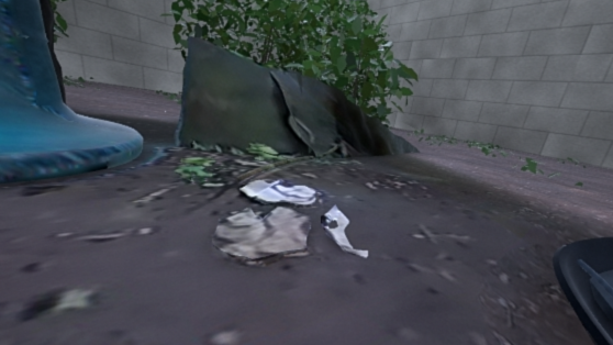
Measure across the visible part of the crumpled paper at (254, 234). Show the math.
Physical span: about 6.9 cm
Endpoints: (214, 234), (308, 234)
Span in pixels = 308 - 214 = 94 px
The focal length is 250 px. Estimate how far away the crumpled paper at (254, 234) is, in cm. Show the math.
Depth = focal length * physical span / span in pixels = 250 * 6.9 / 94 = 18.4 cm
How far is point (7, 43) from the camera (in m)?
0.238
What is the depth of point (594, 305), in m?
0.212
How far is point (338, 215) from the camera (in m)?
0.257
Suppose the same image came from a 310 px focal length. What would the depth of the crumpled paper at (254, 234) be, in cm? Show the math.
Depth = focal length * physical span / span in pixels = 310 * 6.9 / 94 = 22.8 cm
